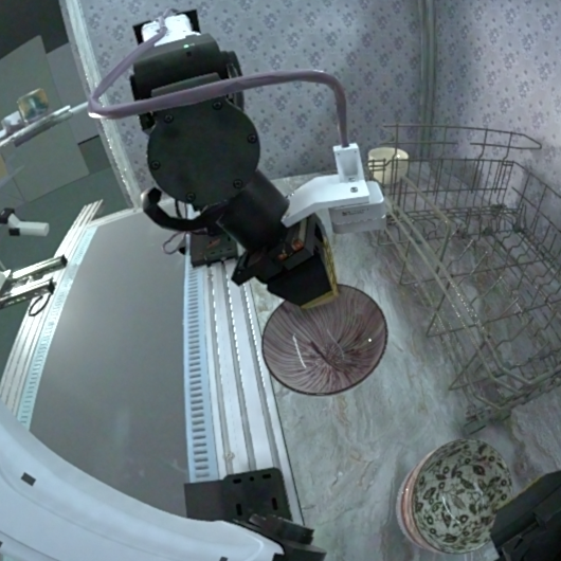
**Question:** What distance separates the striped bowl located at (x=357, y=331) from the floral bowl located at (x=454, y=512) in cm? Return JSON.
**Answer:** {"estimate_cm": 23.1}

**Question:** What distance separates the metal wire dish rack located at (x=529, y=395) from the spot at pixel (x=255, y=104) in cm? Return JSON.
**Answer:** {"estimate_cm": 89.7}

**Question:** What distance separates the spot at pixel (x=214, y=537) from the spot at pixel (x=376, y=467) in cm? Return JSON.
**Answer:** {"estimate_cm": 25.6}

